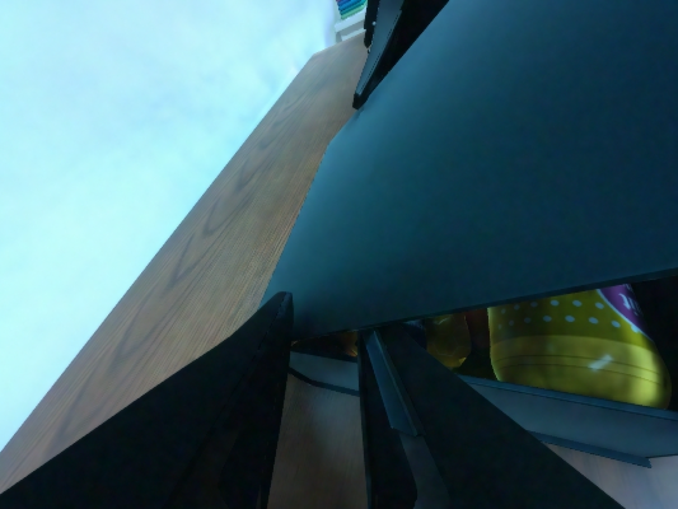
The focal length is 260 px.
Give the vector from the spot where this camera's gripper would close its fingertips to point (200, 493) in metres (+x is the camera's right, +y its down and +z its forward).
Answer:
(-0.013, 0.013, -0.064)

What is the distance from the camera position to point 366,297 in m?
0.070

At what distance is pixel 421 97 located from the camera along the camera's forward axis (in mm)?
112

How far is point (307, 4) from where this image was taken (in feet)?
3.147

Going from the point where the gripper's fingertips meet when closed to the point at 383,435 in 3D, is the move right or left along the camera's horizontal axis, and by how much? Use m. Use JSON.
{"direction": "right", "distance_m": 0.018}

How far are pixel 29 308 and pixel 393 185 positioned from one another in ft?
1.725

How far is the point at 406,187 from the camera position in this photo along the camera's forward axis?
8.3 cm

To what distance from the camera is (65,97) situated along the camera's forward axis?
1.211ft

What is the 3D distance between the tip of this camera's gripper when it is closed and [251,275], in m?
0.228

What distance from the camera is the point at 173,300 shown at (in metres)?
0.328

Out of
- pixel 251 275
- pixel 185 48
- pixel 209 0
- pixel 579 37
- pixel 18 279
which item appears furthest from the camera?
pixel 209 0

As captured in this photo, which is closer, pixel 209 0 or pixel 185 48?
pixel 185 48

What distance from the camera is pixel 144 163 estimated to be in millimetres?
467

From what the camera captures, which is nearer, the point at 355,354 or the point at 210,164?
the point at 355,354

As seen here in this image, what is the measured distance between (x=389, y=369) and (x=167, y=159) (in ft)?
2.030

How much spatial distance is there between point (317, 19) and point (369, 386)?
136.7 cm

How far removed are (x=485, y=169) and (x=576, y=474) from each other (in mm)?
52

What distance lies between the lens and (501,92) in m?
0.068

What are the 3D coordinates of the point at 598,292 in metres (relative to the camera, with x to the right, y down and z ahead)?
(0.107, 0.016, 0.112)

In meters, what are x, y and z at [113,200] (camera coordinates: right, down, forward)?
(-0.391, -0.093, 0.424)

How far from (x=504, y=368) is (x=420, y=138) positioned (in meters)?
0.107

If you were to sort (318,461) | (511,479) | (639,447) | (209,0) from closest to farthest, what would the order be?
1. (511,479)
2. (639,447)
3. (318,461)
4. (209,0)

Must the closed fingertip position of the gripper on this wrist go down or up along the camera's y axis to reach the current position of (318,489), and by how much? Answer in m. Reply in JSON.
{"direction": "down", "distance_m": 0.127}

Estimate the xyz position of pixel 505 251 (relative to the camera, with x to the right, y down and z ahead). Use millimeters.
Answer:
(28, 0, 45)

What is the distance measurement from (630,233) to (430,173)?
0.048 m

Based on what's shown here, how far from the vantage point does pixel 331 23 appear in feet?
3.711
